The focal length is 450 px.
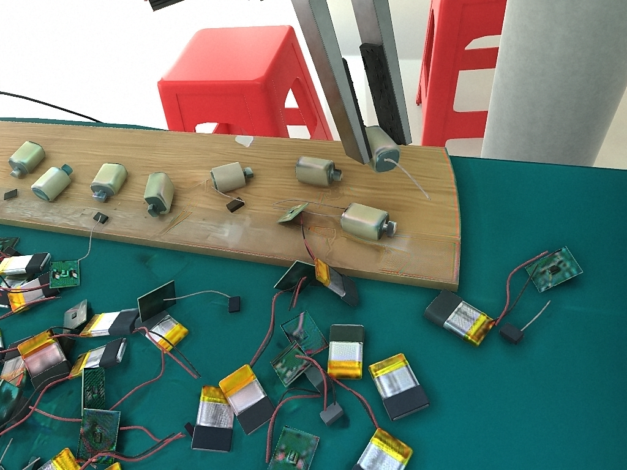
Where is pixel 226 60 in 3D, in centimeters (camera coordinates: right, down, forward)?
(-20.9, -42.0, 108.1)

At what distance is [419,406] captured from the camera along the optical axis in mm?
220

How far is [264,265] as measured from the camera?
29.8 centimetres

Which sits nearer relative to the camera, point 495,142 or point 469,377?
point 469,377

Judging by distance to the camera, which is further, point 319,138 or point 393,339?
point 319,138

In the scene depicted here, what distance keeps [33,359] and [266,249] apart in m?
0.150

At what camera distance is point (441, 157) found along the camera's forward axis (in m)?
0.324

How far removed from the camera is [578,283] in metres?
0.255

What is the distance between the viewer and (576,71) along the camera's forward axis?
1.662 ft

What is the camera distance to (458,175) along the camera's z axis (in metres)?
0.324

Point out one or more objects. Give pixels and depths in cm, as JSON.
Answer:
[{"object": "red stool", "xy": [257, 84], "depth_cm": 100.3}, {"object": "cream motor", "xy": [387, 147], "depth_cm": 23.4}, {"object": "board", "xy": [92, 439], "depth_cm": 23.0}, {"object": "battery", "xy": [398, 381], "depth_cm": 23.0}]

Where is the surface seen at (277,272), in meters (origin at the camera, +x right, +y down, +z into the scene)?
(-0.023, 0.024, 0.293)

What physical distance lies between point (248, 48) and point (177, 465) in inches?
41.62

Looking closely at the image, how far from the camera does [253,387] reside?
23.5 cm

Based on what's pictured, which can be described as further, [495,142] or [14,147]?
[495,142]

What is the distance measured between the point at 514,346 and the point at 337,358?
0.094 metres

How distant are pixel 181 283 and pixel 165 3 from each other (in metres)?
0.171

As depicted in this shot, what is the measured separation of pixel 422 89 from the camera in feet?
4.725
